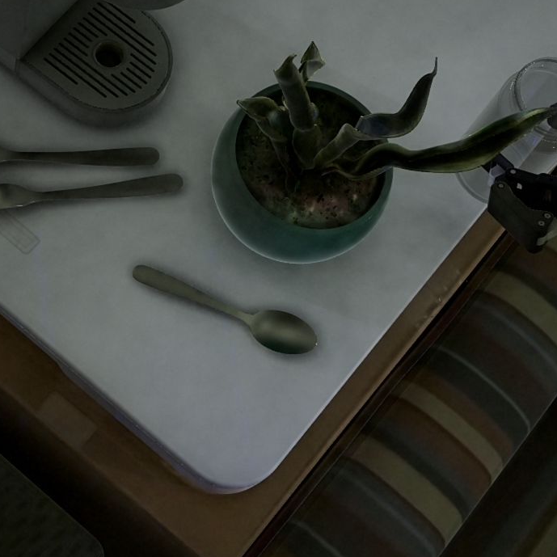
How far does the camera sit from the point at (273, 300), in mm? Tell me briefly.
The depth is 1164 millimetres.
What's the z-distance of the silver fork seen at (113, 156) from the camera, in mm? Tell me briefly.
Estimated at 1169 millimetres.
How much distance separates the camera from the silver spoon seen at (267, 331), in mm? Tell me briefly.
1151 millimetres or so.
